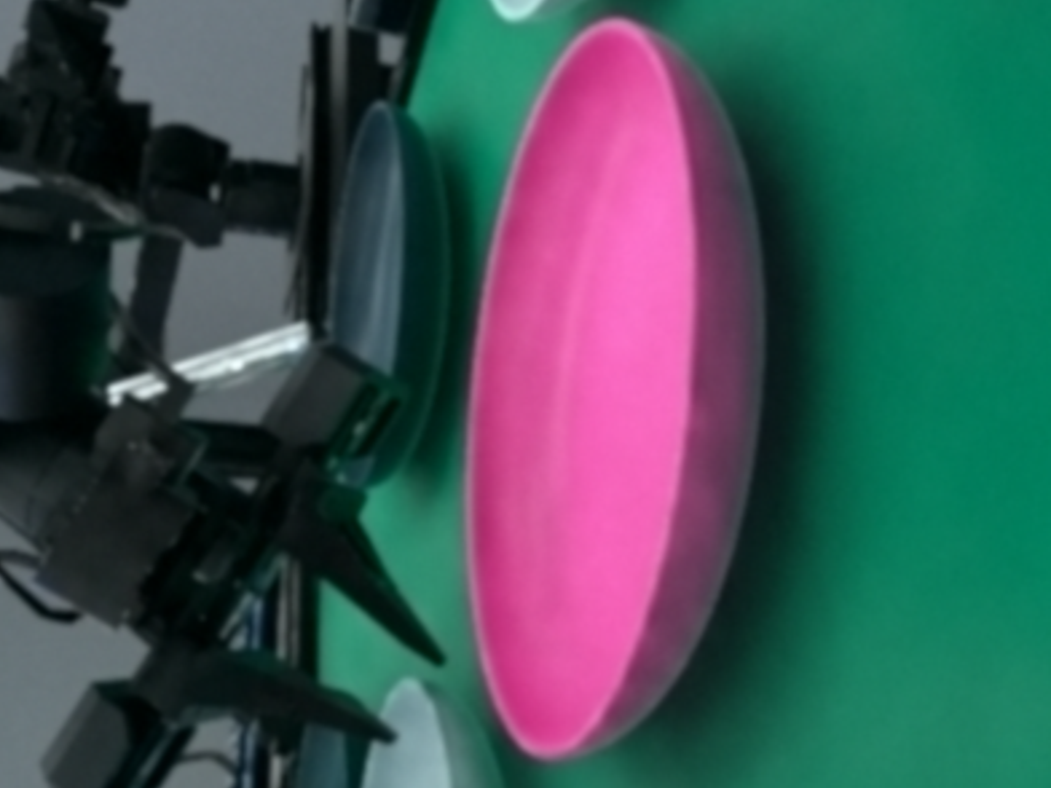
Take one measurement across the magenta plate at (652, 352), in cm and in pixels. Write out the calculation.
Actual span ≈ 18.8 cm
Edge pixels: (576, 755), (656, 32)
Apparent span = √((656 − 576)² + (755 − 32)²) = 727 px
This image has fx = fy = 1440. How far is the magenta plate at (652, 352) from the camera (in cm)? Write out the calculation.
Distance = focal length × actual span / apparent span = 1440 × 18.8 / 727 = 37.2 cm
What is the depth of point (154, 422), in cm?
46.7
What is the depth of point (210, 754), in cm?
93.1
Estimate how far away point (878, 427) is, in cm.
28.8
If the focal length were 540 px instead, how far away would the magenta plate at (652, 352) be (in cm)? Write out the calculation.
Distance = focal length × actual span / apparent span = 540 × 18.8 / 727 = 14.0 cm
